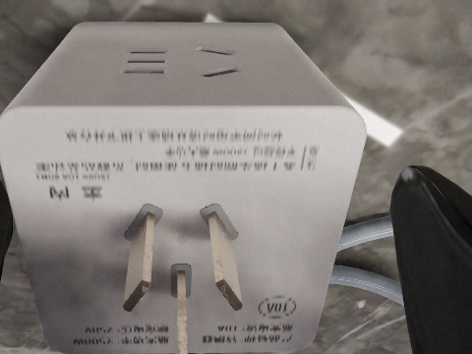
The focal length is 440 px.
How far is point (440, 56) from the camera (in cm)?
12.3
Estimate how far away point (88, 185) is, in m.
0.07
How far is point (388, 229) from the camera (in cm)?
14.7
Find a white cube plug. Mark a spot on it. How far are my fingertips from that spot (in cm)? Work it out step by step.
Where the fingertips would meet: pixel (200, 232), depth ≈ 10.1 cm
White cube plug: pixel (149, 155), depth ≈ 7.1 cm
Forward = object depth - fingertip depth = 7.1 - 10.1 = -3.0 cm
Right of the fingertips ≈ -0.9 cm
Down from the fingertips ≈ -1.6 cm
Total distance = √(forward² + right² + down²) = √((-3.0)² + (-0.9)² + (-1.6)²) = 3.5 cm
